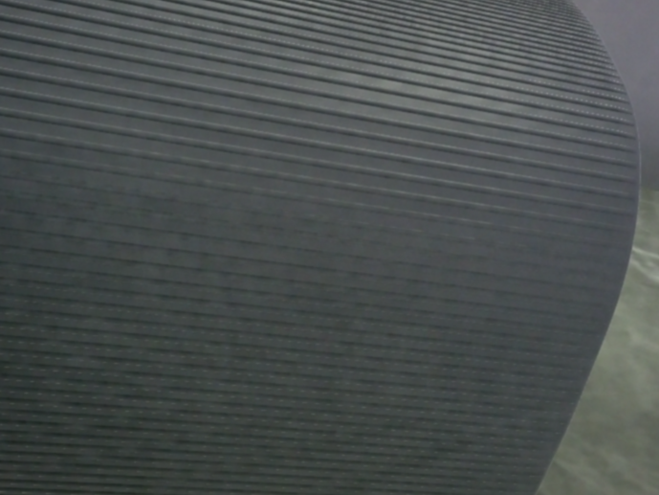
Not the pixel distance, the real one: how far is the point at (558, 476) from the point at (547, 237)?
a. 4 inches b. 2 inches c. 14 inches d. 8 inches
d
Give the depth of the point at (599, 64) relative to the camera.
a. 12 inches b. 23 inches
a
From the camera, how far is the point at (558, 476)?
a. 32 inches b. 16 inches c. 8 inches d. 4 inches
b
With the point at (547, 237) as zero, what's the depth of the point at (647, 486)?
a. 3 inches b. 6 inches
b
